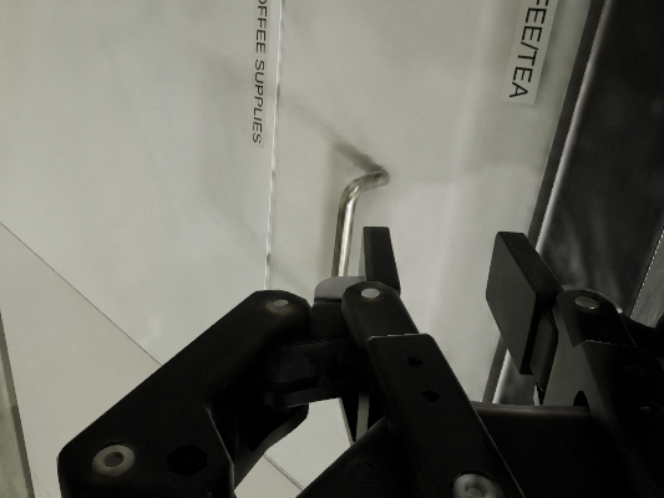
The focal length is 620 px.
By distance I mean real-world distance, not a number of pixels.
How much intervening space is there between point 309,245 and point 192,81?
0.135 meters

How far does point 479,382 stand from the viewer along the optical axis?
0.304 metres

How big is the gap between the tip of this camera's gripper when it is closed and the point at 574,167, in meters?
0.090

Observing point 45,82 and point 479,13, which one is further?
point 45,82

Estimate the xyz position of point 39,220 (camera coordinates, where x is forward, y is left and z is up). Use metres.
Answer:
(0.657, 0.318, 0.030)

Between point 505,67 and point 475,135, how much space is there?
30 millimetres

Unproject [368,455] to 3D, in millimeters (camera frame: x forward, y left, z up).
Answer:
(88, -5, -29)

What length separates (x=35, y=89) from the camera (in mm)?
568

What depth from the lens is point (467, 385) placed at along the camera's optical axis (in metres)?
0.309

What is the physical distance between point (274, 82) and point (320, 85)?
0.115ft

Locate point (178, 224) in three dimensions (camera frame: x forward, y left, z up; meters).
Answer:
(0.456, 0.115, 0.018)

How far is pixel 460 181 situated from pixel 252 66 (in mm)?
146

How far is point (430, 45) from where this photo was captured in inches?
10.61

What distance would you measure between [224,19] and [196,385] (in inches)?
12.00

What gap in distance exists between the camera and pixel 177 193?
44.5cm

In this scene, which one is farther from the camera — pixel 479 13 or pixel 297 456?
pixel 297 456

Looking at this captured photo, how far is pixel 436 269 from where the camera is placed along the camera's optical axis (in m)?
0.302

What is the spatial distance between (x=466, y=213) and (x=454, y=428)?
206 millimetres

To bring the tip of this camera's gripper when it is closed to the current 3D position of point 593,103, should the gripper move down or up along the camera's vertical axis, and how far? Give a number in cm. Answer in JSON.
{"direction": "up", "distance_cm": 5.4}

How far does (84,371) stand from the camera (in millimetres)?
691

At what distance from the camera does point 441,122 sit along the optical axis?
277 millimetres

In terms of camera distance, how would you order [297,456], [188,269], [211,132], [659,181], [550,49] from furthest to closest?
[188,269] → [297,456] → [211,132] → [550,49] → [659,181]

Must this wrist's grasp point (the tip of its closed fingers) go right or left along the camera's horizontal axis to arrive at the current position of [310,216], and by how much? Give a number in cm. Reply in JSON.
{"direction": "left", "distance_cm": 4.1}

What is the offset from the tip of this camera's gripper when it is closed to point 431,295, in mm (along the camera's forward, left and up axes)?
(135, -20, -20)

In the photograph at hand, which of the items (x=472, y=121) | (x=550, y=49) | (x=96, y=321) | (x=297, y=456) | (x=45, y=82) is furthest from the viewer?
(x=96, y=321)

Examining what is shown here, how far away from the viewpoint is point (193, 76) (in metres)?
0.392

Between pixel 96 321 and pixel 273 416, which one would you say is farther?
pixel 96 321
